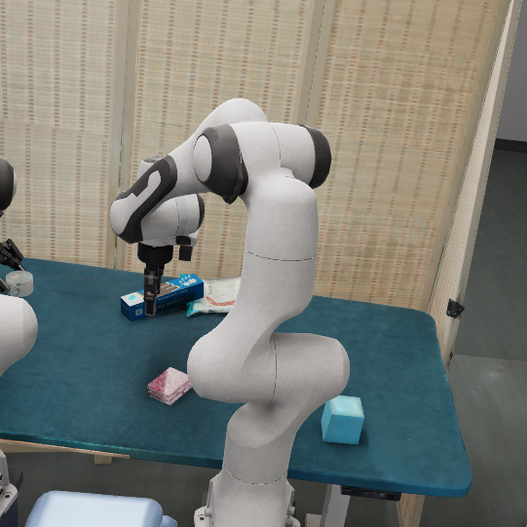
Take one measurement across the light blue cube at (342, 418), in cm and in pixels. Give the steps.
Actual size ≈ 9.6 cm
Edges: (340, 443), (344, 396)
Apparent size = √((344 - 340)² + (443 - 396)²) = 47 px
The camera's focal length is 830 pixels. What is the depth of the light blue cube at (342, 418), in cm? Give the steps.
Distance from the camera = focal length · actual size / apparent size = 830 · 9.6 / 47 = 169.5 cm
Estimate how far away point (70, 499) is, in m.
1.450
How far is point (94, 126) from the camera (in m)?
2.190
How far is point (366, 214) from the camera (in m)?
2.400
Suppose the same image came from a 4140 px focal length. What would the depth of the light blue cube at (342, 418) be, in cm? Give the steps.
Distance from the camera = focal length · actual size / apparent size = 4140 · 9.6 / 47 = 845.6 cm
